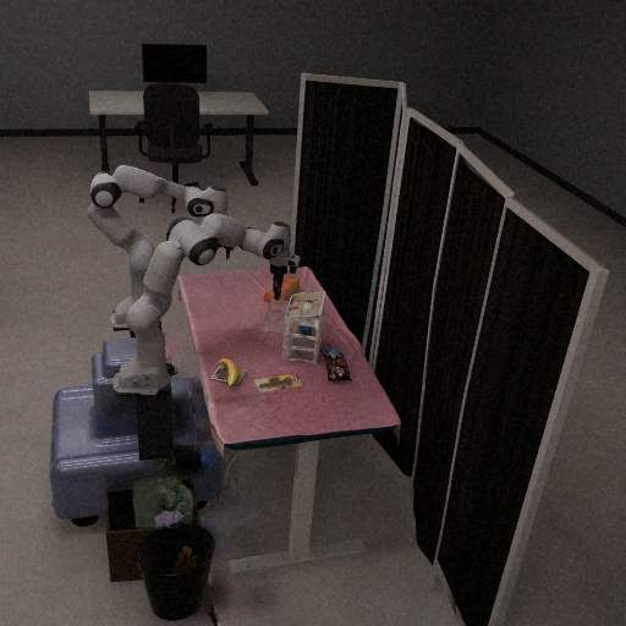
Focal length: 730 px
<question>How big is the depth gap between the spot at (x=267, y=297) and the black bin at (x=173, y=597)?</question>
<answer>About 0.83 meters</answer>
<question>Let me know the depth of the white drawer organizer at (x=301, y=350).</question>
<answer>About 3.11 meters</answer>
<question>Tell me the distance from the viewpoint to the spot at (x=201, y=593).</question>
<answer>About 2.84 meters</answer>
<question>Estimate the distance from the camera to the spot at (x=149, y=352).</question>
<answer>About 2.81 meters</answer>
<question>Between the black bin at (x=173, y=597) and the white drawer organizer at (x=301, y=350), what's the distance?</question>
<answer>About 1.09 meters</answer>
